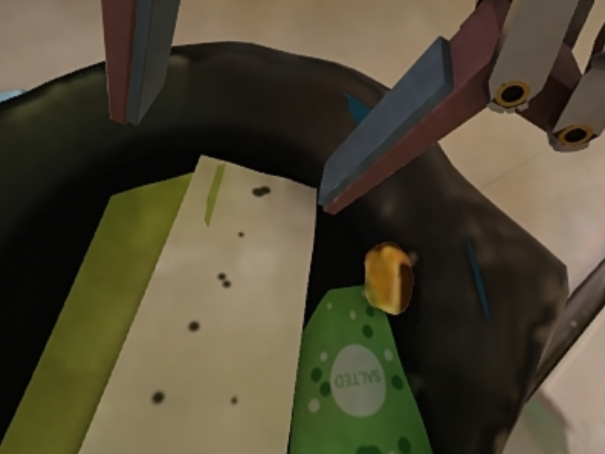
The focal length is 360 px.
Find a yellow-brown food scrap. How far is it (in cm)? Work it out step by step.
Pixel: (382, 285)
Endpoints: (389, 241), (389, 312)
Size in pixels = 312 − 241 = 71 px
Actual size ≈ 4.7 cm
Distance = focal length × actual size ÷ size in pixels = 360 × 4.7 ÷ 71 = 23.8 cm
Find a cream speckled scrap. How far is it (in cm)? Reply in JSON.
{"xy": [193, 433], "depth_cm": 15.0}
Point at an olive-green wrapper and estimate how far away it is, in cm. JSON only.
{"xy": [51, 410], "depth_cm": 13.8}
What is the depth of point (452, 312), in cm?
22.6
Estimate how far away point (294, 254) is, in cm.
22.5
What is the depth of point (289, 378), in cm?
18.2
